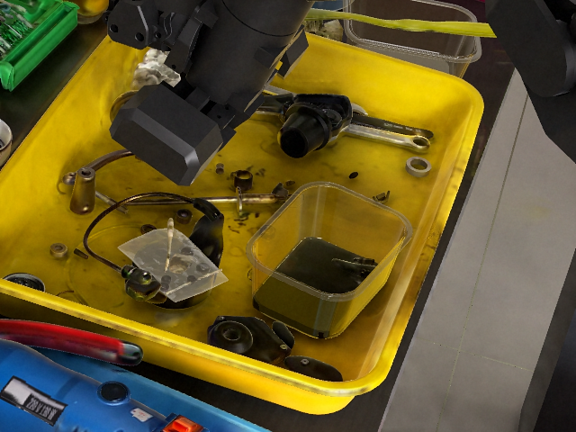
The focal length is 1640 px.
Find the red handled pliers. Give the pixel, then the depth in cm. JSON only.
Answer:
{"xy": [65, 334], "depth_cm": 95.1}

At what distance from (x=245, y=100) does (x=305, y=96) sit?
16.8 centimetres

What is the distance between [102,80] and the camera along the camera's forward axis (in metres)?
1.185

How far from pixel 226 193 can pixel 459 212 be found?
0.169 metres

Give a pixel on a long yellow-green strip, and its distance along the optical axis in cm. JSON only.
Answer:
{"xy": [405, 24], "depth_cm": 126.6}

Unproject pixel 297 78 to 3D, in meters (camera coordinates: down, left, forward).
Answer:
(-0.105, -0.007, 1.254)

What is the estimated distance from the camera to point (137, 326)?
966 mm

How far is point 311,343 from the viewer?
1040mm

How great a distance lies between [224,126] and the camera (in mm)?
1050

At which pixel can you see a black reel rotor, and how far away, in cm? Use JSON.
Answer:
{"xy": [211, 246], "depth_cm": 105.8}

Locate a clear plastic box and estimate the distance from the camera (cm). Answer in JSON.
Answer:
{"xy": [290, 274], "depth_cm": 107.5}

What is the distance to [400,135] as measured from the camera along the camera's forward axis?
1.224 metres

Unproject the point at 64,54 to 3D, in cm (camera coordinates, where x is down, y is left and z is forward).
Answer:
(-12.4, 17.1, 125.5)

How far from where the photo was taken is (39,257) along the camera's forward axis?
1.065 meters

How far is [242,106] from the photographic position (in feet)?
3.451

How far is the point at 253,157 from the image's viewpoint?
1.185 m

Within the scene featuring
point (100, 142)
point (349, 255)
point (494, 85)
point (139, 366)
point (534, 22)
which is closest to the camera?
point (534, 22)

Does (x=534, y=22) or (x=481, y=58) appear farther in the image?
(x=481, y=58)

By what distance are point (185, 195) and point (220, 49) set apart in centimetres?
14.4

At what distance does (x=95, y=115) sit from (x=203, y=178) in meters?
0.094

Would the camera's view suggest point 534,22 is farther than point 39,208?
No
